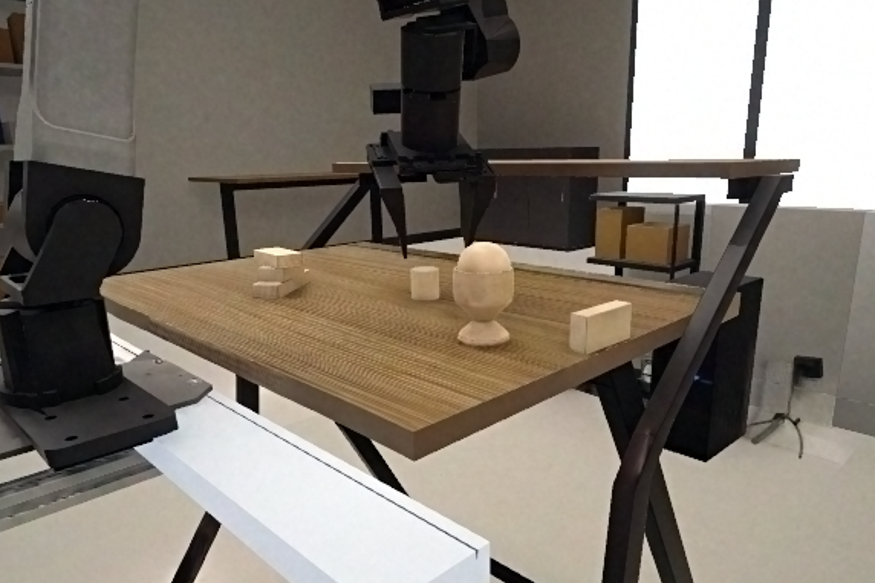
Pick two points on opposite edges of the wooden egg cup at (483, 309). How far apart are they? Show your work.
Actual size ≈ 5.7 cm
Endpoints: (483, 273), (483, 345)
Apparent size = 345 - 273 = 72 px
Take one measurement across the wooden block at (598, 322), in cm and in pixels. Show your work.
Actual size ≈ 3.3 cm
Endpoints: (594, 306), (606, 347)
Apparent size = √((606 - 594)² + (347 - 306)²) = 43 px
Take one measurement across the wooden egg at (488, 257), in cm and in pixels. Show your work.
Actual size ≈ 3.7 cm
Endpoints: (459, 257), (507, 257)
Apparent size = 507 - 459 = 48 px
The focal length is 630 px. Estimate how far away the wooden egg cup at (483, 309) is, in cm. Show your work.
Depth = focal length · actual size / apparent size = 630 · 5.7 / 72 = 49.9 cm
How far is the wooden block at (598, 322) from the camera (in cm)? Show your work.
Depth = focal length · actual size / apparent size = 630 · 3.3 / 43 = 48.3 cm
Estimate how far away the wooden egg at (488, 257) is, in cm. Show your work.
Depth = focal length · actual size / apparent size = 630 · 3.7 / 48 = 48.6 cm
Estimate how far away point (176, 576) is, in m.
0.957
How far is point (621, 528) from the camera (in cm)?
51.5
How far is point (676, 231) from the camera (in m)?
1.993
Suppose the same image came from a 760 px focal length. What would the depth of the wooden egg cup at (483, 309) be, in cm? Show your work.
Depth = focal length · actual size / apparent size = 760 · 5.7 / 72 = 60.2 cm
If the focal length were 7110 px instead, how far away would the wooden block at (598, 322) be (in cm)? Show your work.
Depth = focal length · actual size / apparent size = 7110 · 3.3 / 43 = 545.7 cm
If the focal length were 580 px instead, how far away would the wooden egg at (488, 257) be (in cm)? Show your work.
Depth = focal length · actual size / apparent size = 580 · 3.7 / 48 = 44.7 cm
